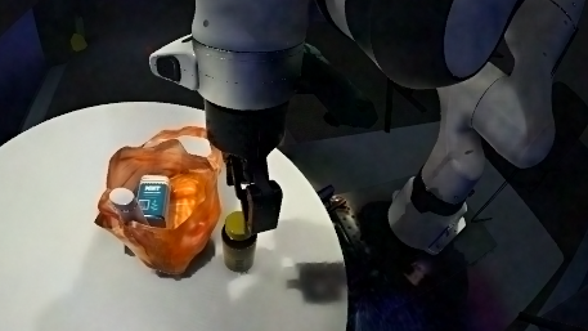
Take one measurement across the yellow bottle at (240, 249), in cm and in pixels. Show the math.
Physical span ~ 4.7 cm
Edge pixels: (222, 247), (255, 251)
Span in pixels = sqrt((255 - 222)**2 + (251 - 247)**2) = 33 px
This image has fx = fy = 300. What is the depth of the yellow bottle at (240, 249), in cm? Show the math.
Depth = focal length * physical span / span in pixels = 300 * 4.7 / 33 = 42.7 cm
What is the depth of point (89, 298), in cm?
36.9
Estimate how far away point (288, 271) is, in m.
0.443
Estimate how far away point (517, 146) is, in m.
0.313
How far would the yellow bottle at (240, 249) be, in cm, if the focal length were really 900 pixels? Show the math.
Depth = focal length * physical span / span in pixels = 900 * 4.7 / 33 = 128.2 cm
